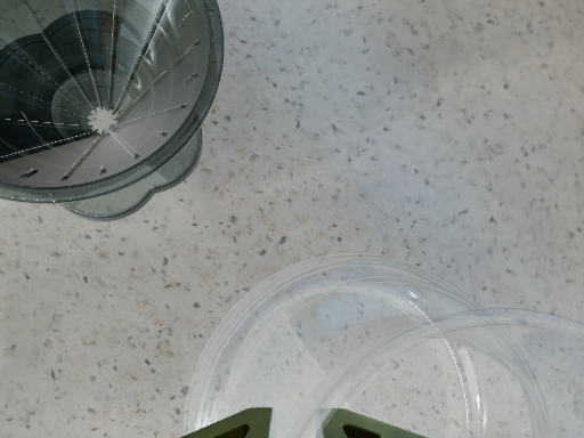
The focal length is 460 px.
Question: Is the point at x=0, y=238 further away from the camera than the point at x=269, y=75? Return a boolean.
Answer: False

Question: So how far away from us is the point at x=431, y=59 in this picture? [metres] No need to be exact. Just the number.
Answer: 0.26

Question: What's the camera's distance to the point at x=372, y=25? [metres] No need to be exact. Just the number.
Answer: 0.26

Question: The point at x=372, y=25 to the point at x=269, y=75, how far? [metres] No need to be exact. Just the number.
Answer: 0.07

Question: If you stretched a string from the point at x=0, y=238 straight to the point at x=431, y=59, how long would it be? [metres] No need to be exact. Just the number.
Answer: 0.24

